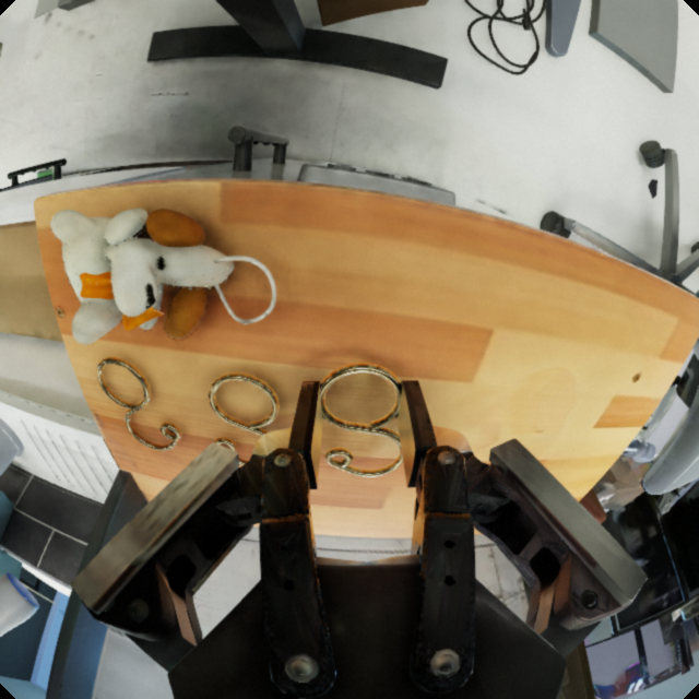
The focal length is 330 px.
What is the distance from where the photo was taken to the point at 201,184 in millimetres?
103

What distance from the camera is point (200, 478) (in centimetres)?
7.7

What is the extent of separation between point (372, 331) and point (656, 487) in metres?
0.67

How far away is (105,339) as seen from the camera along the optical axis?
0.14 metres

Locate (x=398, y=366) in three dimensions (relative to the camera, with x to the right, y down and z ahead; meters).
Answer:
(0.022, 0.008, 0.148)

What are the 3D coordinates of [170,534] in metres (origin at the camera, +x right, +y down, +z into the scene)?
(-0.043, 0.045, 0.064)

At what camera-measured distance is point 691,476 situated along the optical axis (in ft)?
1.29

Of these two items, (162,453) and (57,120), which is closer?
(162,453)

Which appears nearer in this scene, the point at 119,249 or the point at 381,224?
the point at 119,249

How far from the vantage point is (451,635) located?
0.143 ft

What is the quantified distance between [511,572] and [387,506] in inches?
5.65

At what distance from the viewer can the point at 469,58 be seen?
0.46 metres

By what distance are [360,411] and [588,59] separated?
0.91 m

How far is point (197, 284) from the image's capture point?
4.32 inches

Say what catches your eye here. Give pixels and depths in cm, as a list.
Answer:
- curved brass rod (330, 461): 15.2 cm

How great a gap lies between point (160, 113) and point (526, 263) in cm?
77.3

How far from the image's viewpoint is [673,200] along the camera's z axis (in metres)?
0.46
